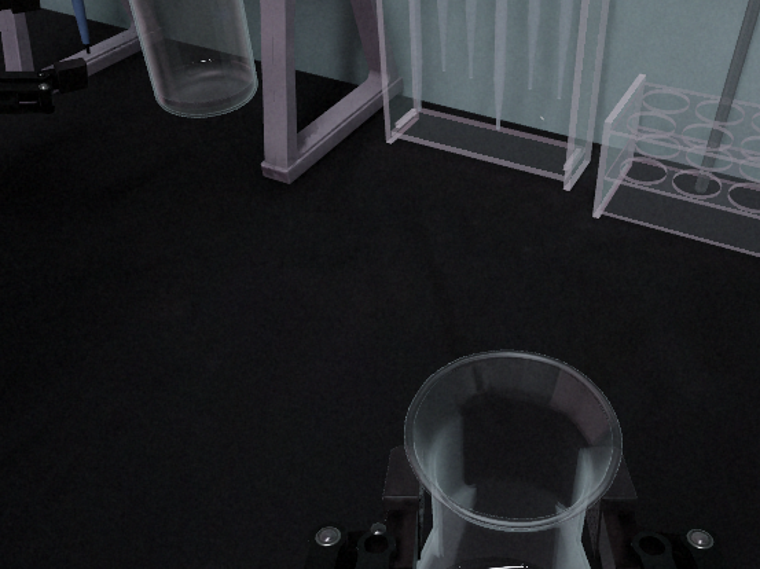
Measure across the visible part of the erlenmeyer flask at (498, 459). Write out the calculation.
Physical span ≈ 4.3 cm
Edge pixels: (408, 459), (620, 459)
Span in pixels = 620 - 408 = 212 px
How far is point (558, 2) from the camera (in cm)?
55.0
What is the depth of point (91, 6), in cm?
81.5
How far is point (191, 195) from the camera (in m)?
0.55
